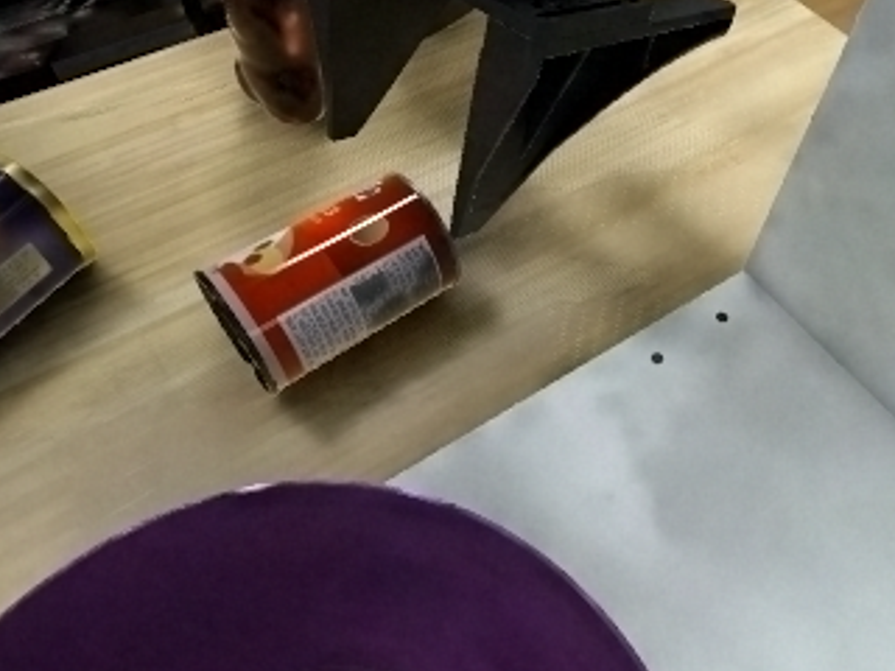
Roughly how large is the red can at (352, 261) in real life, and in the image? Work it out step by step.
True size ≈ 9.5 cm
Edge pixels: (229, 337), (435, 211)
Size in pixels = sqrt((435 - 229)^2 + (337 - 211)^2) = 241 px
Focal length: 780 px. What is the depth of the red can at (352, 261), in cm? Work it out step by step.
Distance = focal length * true size / size in pixels = 780 * 9.5 / 241 = 30.7 cm
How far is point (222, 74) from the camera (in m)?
0.409
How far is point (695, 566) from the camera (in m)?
0.234
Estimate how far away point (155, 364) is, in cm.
30.9
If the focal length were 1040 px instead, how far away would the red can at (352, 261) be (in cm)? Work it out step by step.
Distance = focal length * true size / size in pixels = 1040 * 9.5 / 241 = 41.0 cm
